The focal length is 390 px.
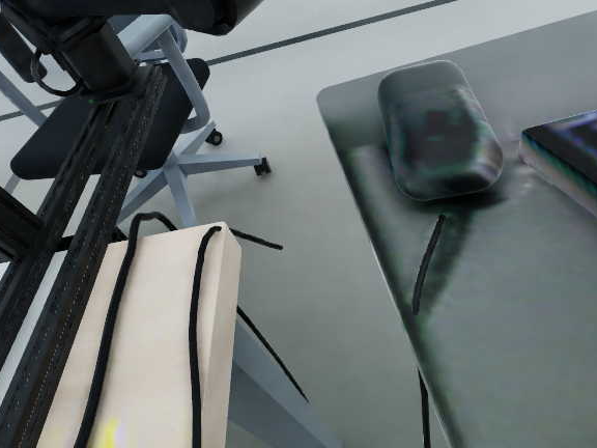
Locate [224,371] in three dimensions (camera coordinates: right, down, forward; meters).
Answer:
(-0.052, 0.105, 0.283)

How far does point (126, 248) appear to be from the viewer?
0.352m

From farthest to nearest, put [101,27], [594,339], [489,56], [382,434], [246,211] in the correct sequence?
[246,211]
[382,434]
[101,27]
[489,56]
[594,339]

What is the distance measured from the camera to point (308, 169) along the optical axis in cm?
155.2

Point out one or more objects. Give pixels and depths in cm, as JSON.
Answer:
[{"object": "mouse", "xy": [424, 136], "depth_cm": 22.3}]

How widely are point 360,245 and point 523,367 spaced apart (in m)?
1.101

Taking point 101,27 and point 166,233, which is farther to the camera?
point 101,27

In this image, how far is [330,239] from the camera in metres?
1.311

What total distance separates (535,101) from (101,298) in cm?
36.0

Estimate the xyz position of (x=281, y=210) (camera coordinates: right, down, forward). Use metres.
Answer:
(-0.061, -0.052, 1.452)

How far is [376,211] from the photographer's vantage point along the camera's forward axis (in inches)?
9.60

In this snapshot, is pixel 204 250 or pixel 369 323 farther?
pixel 369 323

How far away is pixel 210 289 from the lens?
11.80 inches

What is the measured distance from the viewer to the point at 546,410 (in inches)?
6.12

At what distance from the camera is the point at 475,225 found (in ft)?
0.717

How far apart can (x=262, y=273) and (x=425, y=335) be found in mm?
1127

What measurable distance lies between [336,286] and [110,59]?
88.3cm

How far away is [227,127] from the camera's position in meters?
1.881
